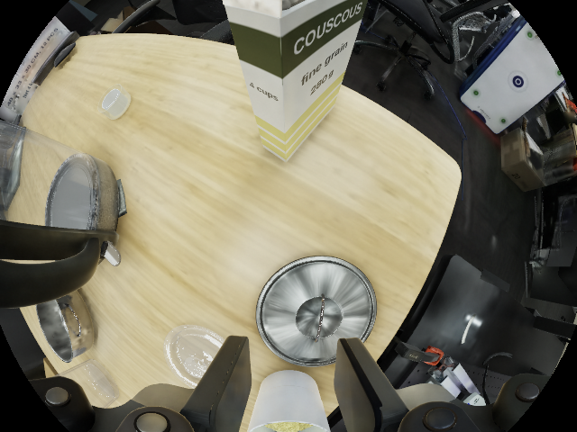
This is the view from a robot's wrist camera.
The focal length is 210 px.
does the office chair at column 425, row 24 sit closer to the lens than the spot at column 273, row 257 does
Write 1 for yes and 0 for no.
0
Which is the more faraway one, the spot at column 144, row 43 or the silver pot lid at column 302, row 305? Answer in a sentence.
That would be the spot at column 144, row 43.
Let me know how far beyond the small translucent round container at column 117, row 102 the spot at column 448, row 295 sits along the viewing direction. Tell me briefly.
By about 2.5 in.
